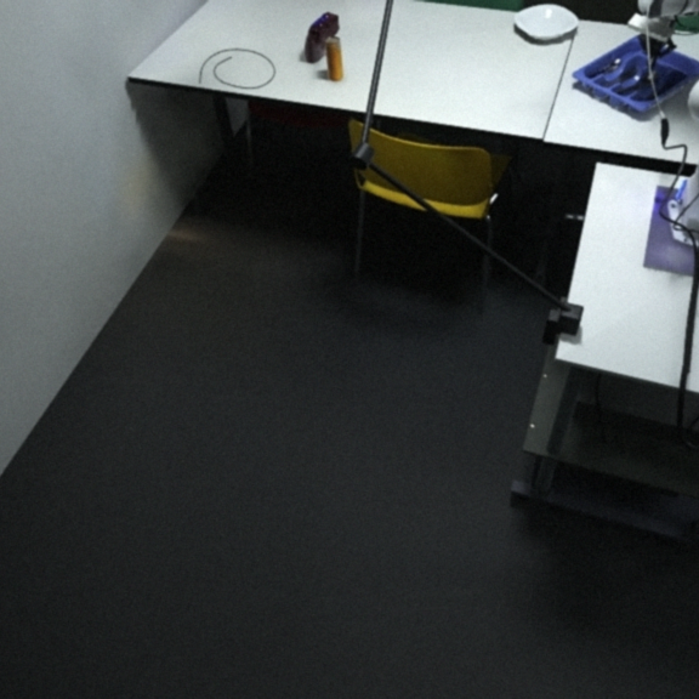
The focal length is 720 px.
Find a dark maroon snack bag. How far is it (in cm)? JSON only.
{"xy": [313, 43], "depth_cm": 250.0}
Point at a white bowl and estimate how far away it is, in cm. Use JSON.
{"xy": [527, 20], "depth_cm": 263.2}
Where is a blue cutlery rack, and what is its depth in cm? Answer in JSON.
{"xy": [636, 60], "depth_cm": 240.9}
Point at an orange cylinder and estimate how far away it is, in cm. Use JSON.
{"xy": [334, 63], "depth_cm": 242.9}
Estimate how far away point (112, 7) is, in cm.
246.8
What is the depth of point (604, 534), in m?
2.199
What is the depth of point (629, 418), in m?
2.014
